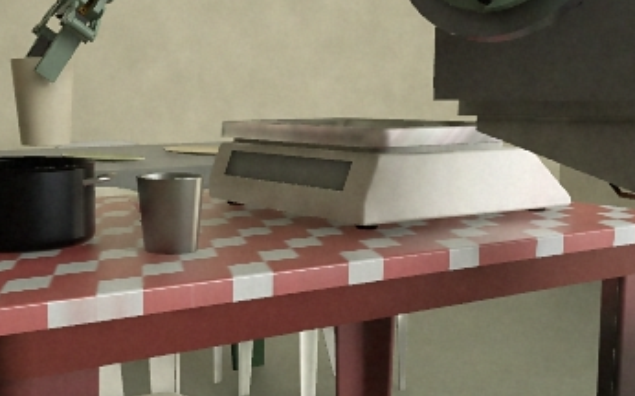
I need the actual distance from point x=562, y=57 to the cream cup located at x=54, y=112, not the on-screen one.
In the real scene, point x=562, y=57 and the cream cup located at x=54, y=112 are separated by 48.4 centimetres, point to point.
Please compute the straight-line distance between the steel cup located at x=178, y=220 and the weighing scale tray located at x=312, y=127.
The segment joining the steel cup located at x=178, y=220 and the weighing scale tray located at x=312, y=127 has a length of 29.3 centimetres.
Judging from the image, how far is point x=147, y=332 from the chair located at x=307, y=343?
The distance of point x=147, y=332 from the chair located at x=307, y=343 is about 163.5 centimetres.
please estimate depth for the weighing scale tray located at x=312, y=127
From where the picture was taken, the weighing scale tray located at x=312, y=127 is about 108.9 centimetres away.
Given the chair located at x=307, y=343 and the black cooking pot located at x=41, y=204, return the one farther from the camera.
Ranking the chair located at x=307, y=343 and the black cooking pot located at x=41, y=204 by depth, the farther comes out as the chair.
